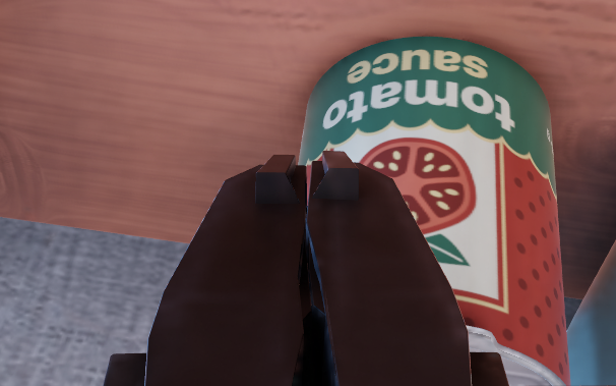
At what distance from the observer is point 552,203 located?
20.5 centimetres

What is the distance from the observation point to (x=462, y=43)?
21.3cm

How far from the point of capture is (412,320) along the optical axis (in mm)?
98

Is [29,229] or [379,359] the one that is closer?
[379,359]

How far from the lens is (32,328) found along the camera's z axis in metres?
0.286

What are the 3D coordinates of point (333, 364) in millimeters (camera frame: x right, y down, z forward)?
(3, 18, 93)

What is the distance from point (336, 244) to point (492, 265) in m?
0.076

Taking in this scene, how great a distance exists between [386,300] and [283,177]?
0.026 meters

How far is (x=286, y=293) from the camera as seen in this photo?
0.338 ft

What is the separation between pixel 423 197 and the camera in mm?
185

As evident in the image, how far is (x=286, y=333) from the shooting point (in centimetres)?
9.7

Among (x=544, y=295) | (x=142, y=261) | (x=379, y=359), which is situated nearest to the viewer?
(x=379, y=359)

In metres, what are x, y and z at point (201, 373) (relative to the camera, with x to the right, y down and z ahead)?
(-0.011, 0.018, 0.093)

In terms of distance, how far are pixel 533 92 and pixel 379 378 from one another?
142 mm

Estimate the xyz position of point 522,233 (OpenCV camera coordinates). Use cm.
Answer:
(4.5, 0.8, 18.7)

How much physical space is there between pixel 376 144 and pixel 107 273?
13.7 centimetres

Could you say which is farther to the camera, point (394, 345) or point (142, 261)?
point (142, 261)

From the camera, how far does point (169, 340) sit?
9.7 centimetres

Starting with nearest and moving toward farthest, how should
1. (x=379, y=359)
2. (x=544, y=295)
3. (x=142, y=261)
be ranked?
(x=379, y=359) → (x=544, y=295) → (x=142, y=261)

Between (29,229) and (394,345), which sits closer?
(394,345)

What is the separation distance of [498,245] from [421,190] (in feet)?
0.063

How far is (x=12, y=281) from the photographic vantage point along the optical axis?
296 mm
